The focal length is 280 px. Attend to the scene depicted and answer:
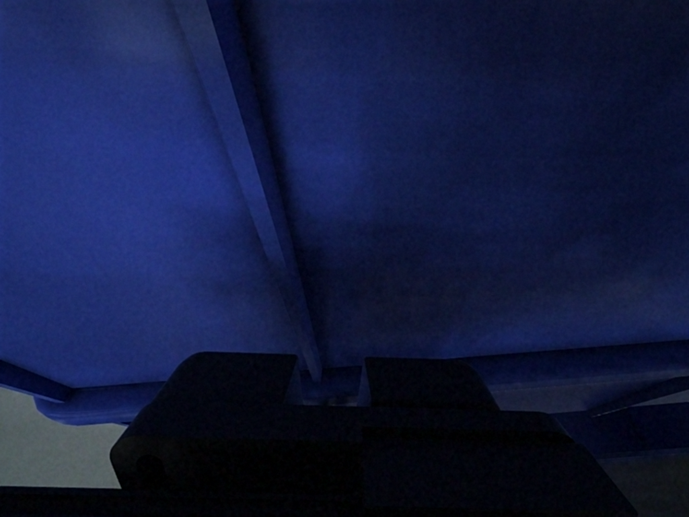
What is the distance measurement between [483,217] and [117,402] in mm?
157

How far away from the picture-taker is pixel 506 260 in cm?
7.5

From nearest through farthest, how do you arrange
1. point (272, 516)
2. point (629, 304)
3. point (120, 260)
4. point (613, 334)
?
point (272, 516) < point (120, 260) < point (629, 304) < point (613, 334)

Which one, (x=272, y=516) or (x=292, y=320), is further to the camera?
(x=292, y=320)

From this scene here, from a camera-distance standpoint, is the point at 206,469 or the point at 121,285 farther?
the point at 121,285

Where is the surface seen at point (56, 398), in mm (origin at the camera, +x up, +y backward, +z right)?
(-58, -117, -119)

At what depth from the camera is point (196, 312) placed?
8.4 centimetres

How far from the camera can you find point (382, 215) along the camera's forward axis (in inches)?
2.36

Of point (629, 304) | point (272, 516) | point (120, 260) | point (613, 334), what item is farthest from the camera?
point (613, 334)

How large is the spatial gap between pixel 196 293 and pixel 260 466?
5.1cm

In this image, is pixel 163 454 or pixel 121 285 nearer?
pixel 163 454

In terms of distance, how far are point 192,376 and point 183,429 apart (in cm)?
1.0

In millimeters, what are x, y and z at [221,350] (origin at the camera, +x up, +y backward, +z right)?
(-34, -105, -46)

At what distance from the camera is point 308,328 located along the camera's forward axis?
3.45 inches

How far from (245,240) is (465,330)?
0.284 ft

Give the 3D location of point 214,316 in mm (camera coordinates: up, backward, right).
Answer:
(-18, -86, -40)

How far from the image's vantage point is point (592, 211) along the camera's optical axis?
63mm

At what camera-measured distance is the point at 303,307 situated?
0.260 feet

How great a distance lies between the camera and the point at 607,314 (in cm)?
10.5

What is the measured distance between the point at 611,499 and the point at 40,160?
9.1 centimetres

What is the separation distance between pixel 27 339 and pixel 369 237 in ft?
0.370

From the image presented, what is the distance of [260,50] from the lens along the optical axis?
1.45 inches

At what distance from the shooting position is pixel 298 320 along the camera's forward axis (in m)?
0.077
